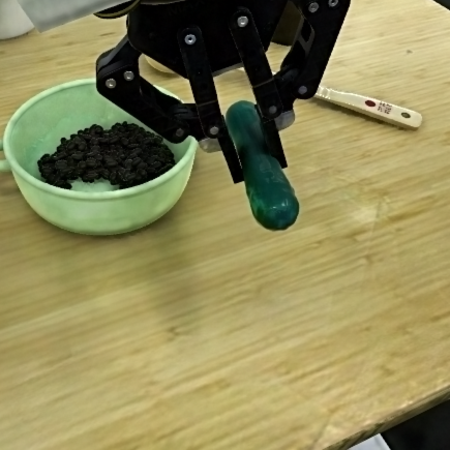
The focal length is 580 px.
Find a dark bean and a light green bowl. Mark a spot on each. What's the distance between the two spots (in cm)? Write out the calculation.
Dark bean: pixel (95, 167), depth ≈ 48.9 cm
Light green bowl: pixel (63, 111), depth ≈ 52.1 cm
Difference in the image plane ≈ 6.1 cm
Depth difference = 52.1 − 48.9 = 3.2 cm
Distance = √(difference in the image plane² + depth difference²) = √(6.1² + 3.2²) = 6.9 cm
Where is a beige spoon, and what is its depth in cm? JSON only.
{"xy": [324, 93], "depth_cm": 58.3}
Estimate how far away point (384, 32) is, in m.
0.711
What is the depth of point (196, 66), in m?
0.287
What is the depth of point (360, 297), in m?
0.415
